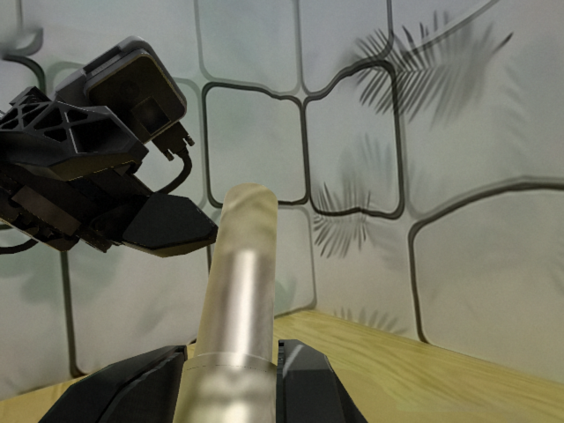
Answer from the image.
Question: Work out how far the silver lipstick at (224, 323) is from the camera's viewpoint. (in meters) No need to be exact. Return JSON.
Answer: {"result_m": 0.07}

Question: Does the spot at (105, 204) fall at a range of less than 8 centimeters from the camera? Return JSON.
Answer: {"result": false}

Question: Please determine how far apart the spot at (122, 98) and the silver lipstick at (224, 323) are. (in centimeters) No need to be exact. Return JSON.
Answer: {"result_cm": 16}

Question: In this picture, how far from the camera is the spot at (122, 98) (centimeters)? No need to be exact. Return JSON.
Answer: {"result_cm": 18}

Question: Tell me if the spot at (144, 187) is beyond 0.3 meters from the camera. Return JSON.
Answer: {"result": false}

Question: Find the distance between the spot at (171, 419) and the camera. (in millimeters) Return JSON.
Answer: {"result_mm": 65}

